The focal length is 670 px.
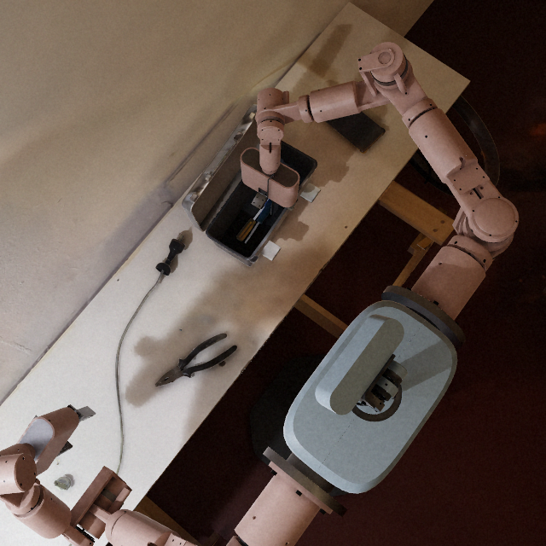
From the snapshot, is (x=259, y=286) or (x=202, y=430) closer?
(x=259, y=286)

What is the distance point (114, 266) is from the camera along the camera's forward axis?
5.588 ft

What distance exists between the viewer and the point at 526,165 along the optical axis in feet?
8.657

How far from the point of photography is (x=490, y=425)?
237.9 cm

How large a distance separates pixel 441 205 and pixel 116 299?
1.426 m

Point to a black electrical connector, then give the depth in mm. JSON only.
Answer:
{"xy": [176, 245], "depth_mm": 1690}

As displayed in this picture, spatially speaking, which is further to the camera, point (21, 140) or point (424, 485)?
point (424, 485)

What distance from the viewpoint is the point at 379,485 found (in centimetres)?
232.8

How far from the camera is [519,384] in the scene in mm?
2416

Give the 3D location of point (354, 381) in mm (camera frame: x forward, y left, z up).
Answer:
(912, -111, -149)

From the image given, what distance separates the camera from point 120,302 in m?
1.693

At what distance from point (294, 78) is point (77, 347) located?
0.930 metres

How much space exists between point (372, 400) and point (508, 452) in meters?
1.644

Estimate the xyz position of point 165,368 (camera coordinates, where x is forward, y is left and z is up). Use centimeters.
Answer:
(164.9, 26.5, -23.7)

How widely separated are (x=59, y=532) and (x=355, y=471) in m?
0.552

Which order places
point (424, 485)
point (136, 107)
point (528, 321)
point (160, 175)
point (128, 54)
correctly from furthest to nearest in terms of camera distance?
point (528, 321)
point (424, 485)
point (160, 175)
point (136, 107)
point (128, 54)

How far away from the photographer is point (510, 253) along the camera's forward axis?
2.545 m

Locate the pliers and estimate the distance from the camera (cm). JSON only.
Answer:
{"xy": [188, 371], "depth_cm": 162.5}

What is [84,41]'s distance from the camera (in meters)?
1.064
